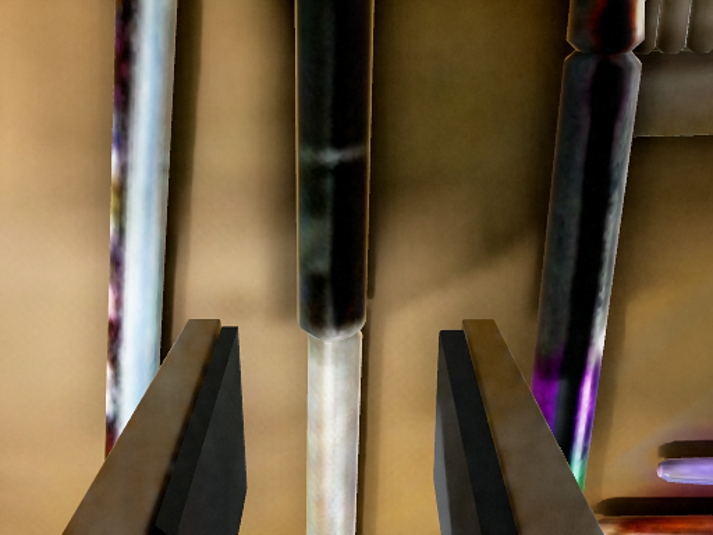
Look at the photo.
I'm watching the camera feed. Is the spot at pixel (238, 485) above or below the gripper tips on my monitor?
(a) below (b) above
(a)
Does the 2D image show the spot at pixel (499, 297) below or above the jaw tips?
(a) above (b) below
(a)
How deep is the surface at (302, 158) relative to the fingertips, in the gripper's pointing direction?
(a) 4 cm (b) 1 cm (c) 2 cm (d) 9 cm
(c)
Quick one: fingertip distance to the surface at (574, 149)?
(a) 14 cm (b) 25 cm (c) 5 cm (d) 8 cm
(c)
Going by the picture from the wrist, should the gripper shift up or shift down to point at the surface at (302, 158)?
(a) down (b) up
(b)
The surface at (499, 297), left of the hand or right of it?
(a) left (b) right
(b)
